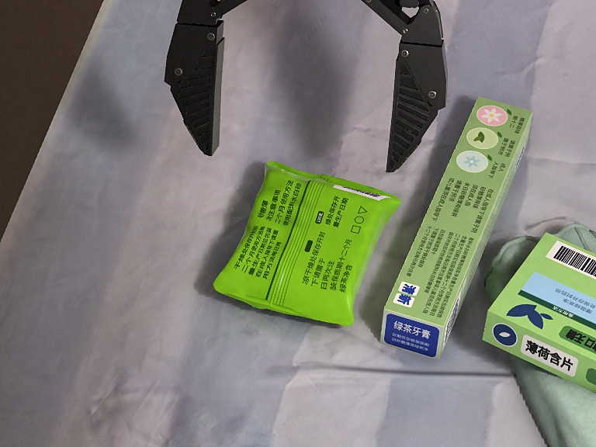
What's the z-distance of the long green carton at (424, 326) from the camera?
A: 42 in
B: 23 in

A

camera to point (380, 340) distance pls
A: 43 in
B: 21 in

A

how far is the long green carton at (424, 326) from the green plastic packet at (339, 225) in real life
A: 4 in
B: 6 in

A

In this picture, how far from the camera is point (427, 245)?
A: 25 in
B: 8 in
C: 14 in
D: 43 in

D

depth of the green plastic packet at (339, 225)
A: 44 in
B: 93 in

A

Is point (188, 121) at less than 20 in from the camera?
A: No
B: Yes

A

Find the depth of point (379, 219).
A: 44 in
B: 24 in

A

